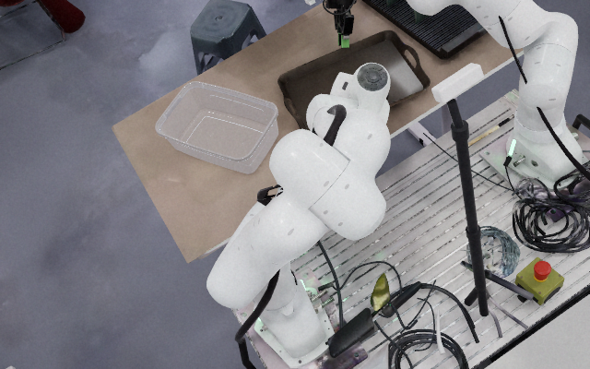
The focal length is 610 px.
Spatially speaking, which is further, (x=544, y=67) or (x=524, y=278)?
(x=524, y=278)

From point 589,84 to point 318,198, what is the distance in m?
2.174

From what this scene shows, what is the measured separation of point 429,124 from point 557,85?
4.739ft

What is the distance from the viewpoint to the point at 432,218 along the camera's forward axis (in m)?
1.666

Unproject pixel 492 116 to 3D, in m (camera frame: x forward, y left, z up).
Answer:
(1.810, -0.587, 0.201)

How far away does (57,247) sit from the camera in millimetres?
2837

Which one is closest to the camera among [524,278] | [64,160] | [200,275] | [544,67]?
[544,67]

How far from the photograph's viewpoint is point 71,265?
2765mm

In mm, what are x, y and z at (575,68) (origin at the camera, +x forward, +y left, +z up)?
(2775, -1278, 527)

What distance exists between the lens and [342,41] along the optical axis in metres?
1.833

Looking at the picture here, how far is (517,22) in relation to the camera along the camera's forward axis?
4.290 ft

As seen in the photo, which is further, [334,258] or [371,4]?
[371,4]

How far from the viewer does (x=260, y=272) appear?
1.184 m

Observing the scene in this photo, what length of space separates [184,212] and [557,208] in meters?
0.985

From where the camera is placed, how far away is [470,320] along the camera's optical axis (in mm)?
1470

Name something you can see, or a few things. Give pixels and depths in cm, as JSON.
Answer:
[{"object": "clear plastic box", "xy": [223, 136], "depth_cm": 180.0}]

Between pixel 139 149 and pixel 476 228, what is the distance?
3.482 ft

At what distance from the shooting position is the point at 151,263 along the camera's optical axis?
2.678 m
